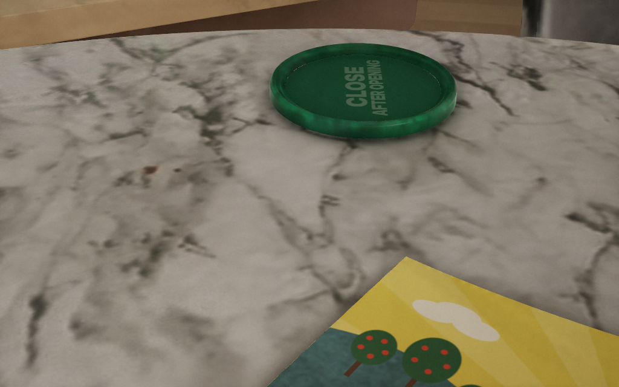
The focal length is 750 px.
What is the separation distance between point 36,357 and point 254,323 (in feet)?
0.205

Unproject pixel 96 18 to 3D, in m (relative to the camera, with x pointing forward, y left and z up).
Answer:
(0.548, 0.157, 0.129)

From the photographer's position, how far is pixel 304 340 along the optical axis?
0.713 ft

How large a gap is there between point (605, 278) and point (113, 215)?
17.0 cm

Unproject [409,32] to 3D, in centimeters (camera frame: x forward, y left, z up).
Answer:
(41.7, -5.6, 9.0)

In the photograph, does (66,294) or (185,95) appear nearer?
(66,294)

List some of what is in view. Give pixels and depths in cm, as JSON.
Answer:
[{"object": "green lid", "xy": [369, 91], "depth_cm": 34.4}]

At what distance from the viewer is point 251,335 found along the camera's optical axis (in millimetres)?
219

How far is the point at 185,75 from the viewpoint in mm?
369

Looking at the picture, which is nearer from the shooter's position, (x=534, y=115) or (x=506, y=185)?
(x=506, y=185)

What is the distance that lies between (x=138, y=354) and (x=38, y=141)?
0.138 metres

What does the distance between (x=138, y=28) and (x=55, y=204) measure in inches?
12.62

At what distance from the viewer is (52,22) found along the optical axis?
1.758 feet

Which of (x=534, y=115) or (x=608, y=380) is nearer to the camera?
(x=608, y=380)

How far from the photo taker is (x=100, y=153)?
305 mm

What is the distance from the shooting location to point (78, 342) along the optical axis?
8.51 inches

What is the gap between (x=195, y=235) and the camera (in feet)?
0.851

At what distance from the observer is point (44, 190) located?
0.927 feet
